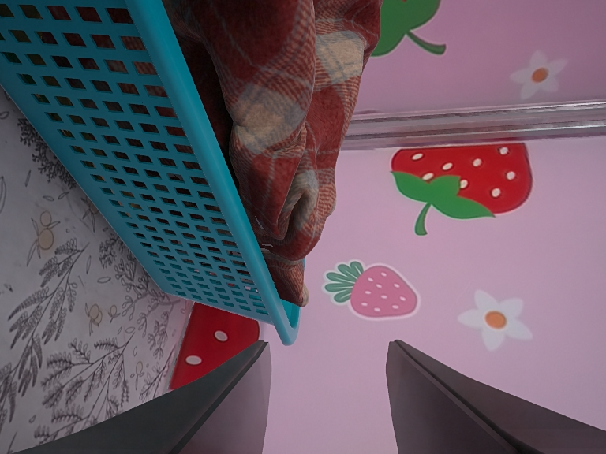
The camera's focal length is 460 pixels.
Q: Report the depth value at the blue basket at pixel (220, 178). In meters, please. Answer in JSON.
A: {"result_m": 0.209}
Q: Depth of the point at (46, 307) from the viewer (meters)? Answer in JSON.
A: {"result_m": 0.251}
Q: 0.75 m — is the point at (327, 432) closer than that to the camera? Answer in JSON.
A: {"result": true}
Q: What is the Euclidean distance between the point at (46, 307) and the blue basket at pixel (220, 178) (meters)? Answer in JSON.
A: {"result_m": 0.125}
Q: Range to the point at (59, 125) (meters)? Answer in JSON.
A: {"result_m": 0.233}
